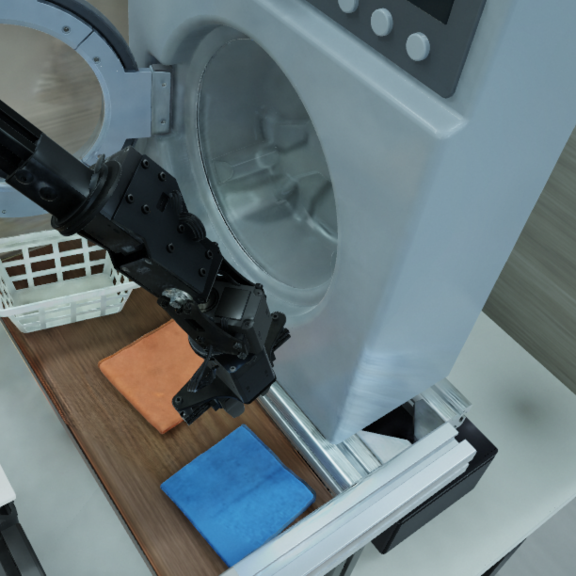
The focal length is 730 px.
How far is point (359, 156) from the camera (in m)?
0.48
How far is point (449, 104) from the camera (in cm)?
42.5
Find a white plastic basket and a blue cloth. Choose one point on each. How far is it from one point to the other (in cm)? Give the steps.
White plastic basket: at (79, 296), depth: about 71.6 cm
Blue cloth: at (234, 513), depth: about 63.4 cm
Gap in the image plane: about 24.4 cm
Depth gap = 71.6 - 63.4 = 8.2 cm
Total distance = sqrt(gap in the image plane^2 + depth gap^2) = sqrt(24.4^2 + 8.2^2) = 25.7 cm
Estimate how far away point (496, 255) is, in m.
0.59
